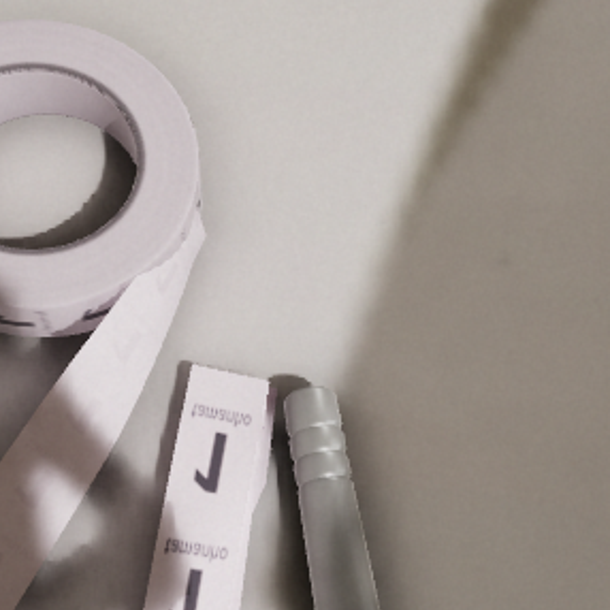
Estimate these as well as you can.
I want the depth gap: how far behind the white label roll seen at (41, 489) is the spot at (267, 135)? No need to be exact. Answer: 2 inches
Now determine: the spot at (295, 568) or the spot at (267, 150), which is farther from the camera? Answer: The spot at (267, 150)
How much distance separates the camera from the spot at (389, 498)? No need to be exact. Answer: 7 inches
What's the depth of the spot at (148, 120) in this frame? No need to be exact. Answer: 7 inches
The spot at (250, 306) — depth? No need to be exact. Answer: 8 inches
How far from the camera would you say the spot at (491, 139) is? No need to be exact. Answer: 8 inches
